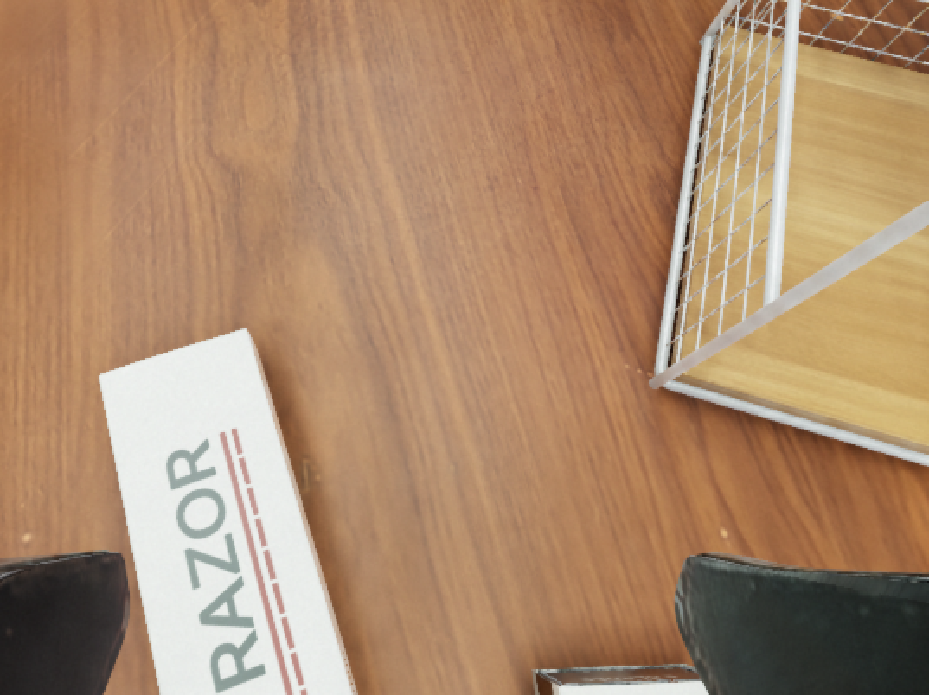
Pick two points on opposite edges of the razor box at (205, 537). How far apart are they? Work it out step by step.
True span ≈ 5.7 cm
Edges: (135, 558), (304, 510)
Span in pixels = √((304 - 135)² + (558 - 510)²) = 176 px
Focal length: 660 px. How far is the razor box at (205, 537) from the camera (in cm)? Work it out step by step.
Distance = focal length × true span / span in pixels = 660 × 5.7 / 176 = 21.4 cm
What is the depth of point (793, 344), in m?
0.270
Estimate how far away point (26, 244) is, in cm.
29.7
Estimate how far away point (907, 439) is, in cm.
25.6
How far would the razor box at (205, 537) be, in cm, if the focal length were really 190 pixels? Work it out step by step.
Distance = focal length × true span / span in pixels = 190 × 5.7 / 176 = 6.2 cm
